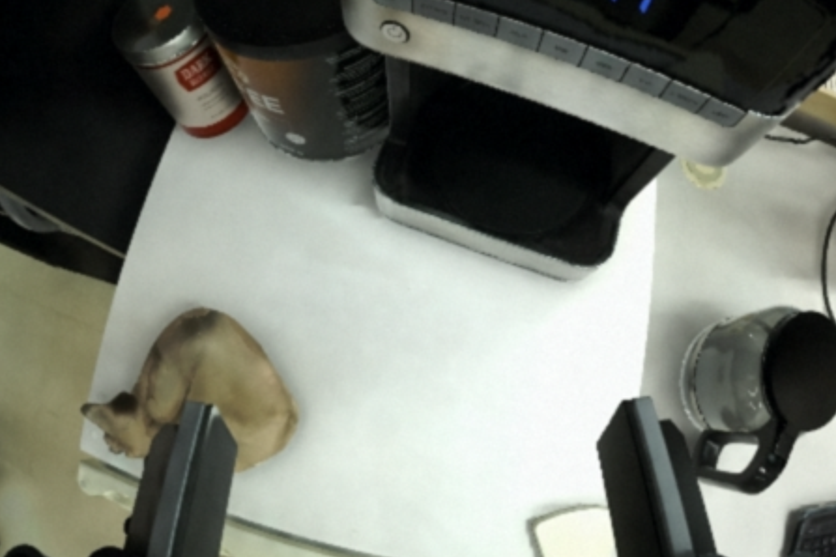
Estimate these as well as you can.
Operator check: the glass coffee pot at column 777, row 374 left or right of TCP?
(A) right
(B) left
(A) right
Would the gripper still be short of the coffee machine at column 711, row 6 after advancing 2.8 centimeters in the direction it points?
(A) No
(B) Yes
(B) Yes
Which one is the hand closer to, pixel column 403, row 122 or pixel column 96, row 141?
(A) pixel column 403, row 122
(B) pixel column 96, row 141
(A) pixel column 403, row 122
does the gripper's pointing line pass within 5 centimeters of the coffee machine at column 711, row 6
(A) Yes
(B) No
(B) No
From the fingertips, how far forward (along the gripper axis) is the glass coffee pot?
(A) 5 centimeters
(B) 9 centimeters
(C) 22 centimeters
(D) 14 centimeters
(D) 14 centimeters
